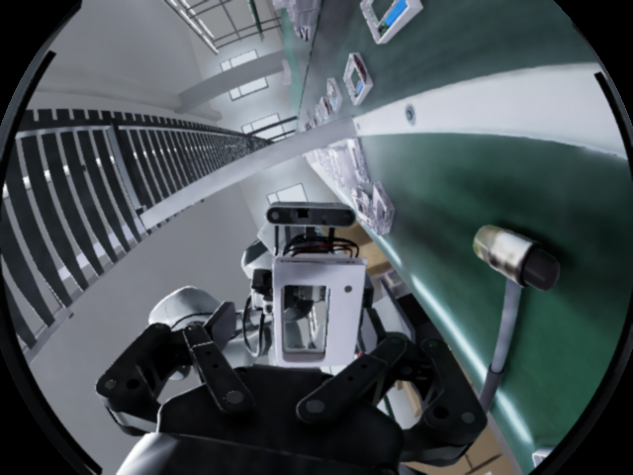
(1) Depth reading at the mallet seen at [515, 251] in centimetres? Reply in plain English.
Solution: 10.5 centimetres, roughly.
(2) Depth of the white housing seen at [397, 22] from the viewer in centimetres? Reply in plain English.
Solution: Maybe 13.8 centimetres.
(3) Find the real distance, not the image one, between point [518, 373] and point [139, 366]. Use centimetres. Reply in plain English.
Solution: I'd say 28.3 centimetres.
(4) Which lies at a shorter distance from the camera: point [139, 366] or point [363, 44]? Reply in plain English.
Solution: I'd say point [139, 366].
